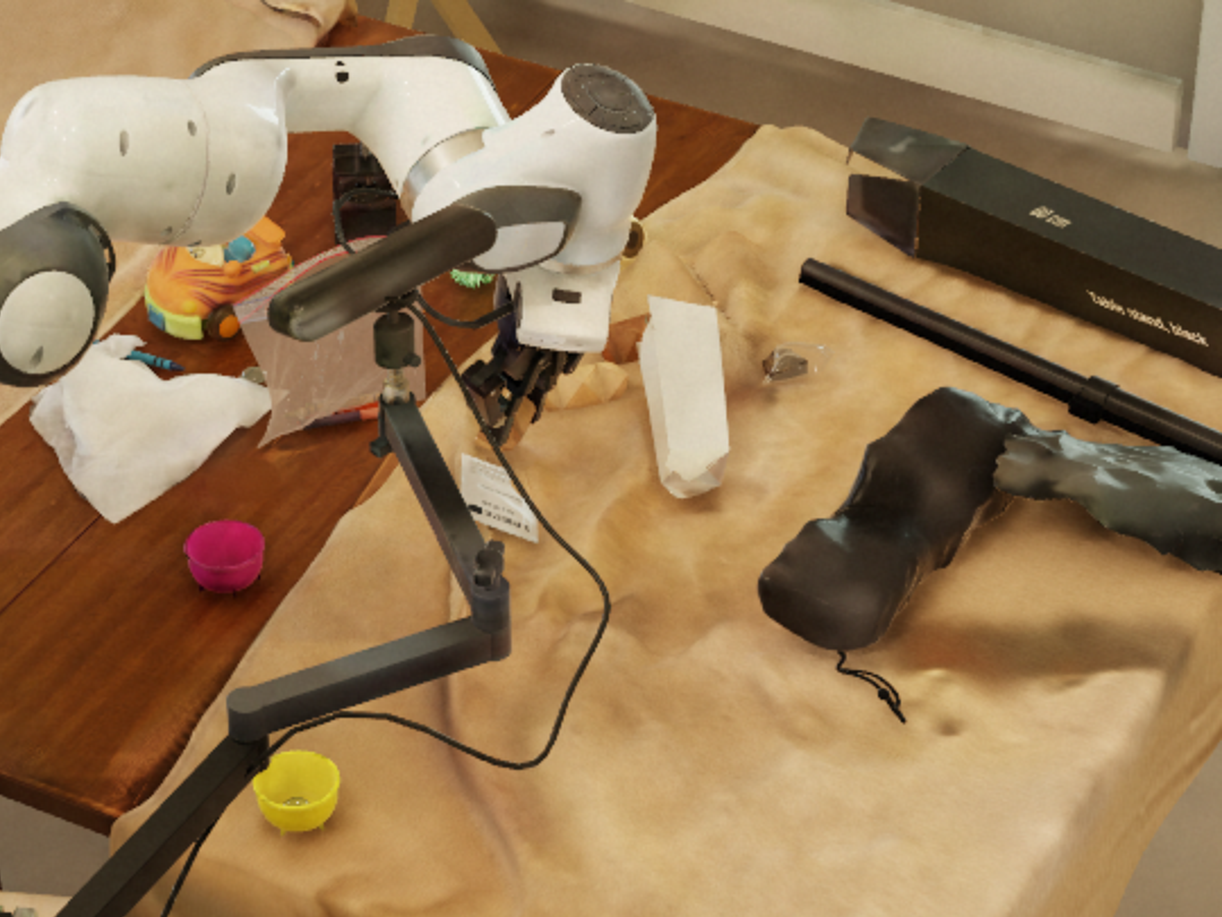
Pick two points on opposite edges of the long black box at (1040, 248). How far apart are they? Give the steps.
Physical span: about 9.6 cm
Endpoints: (1022, 294), (1065, 185)
Apparent span = sqrt((1065 - 1022)^2 + (294 - 185)^2) = 117 px
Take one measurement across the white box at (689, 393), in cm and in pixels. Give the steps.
Physical span: about 5.9 cm
Endpoints: (647, 398), (724, 390)
Apparent span = sqrt((724 - 647)^2 + (398 - 390)^2) = 77 px
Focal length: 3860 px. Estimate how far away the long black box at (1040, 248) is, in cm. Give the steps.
Depth = focal length * physical span / apparent span = 3860 * 9.6 / 117 = 316.7 cm
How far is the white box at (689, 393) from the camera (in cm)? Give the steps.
Depth = focal length * physical span / apparent span = 3860 * 5.9 / 77 = 295.8 cm
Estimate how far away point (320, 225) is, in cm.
325.6
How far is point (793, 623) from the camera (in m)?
2.763
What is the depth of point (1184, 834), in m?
3.736
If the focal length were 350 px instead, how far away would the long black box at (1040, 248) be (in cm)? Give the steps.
Depth = focal length * physical span / apparent span = 350 * 9.6 / 117 = 28.7 cm
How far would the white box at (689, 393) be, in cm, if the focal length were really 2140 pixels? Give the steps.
Depth = focal length * physical span / apparent span = 2140 * 5.9 / 77 = 164.0 cm
